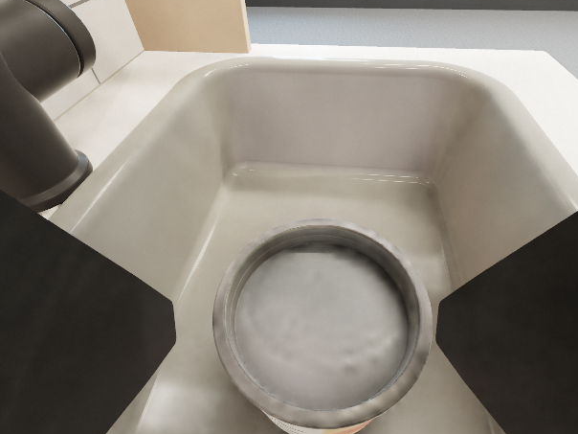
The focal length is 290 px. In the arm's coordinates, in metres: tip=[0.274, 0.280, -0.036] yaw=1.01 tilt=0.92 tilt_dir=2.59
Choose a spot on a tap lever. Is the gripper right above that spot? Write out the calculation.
Tap lever: pixel (81, 38)
Going straight down, the gripper lands at: (306, 343)
Gap right in the image ≈ -0.083 m
Gap up in the image ≈ 0.092 m
Image right, in the arm's axes = (cos(yaw), sin(yaw)) = (cos(1.01), sin(1.01)) = (0.532, 0.847)
Image up, in the arm's axes = (-sin(yaw), cos(yaw)) = (-0.847, 0.532)
Move = gap right × image right + gap up × image up = -0.083 × (0.532, 0.847) + 0.092 × (-0.847, 0.532) = (-0.122, -0.021) m
Goal = tip + move = (0.274, 0.280) + (-0.122, -0.021) = (0.152, 0.259) m
Distance to move = √((-0.122)² + (-0.021)²) = 0.124 m
Lined up (within 0.02 m)? 0.124 ≥ 0.02, so no
